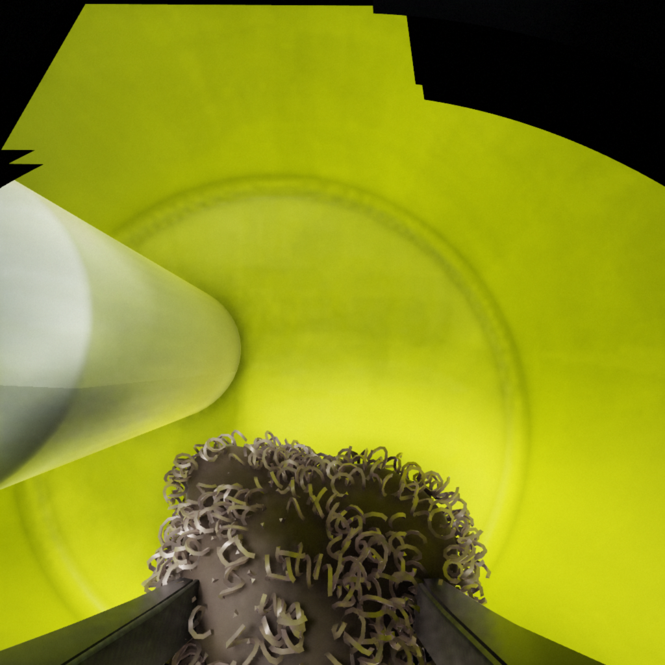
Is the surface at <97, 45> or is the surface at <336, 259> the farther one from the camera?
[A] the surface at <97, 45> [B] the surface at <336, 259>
[B] the surface at <336, 259>
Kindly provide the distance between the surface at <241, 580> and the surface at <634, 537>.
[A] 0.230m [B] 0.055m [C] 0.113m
[C] 0.113m
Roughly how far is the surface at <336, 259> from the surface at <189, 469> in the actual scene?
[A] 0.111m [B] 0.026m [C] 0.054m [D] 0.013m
[A] 0.111m
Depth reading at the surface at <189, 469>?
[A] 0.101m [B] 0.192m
[A] 0.101m
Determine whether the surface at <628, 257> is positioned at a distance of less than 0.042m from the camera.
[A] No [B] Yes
[A] No
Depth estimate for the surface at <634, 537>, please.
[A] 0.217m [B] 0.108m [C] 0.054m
[B] 0.108m
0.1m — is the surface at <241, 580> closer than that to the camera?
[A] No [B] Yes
[B] Yes
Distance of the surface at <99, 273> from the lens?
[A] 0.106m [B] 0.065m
[B] 0.065m
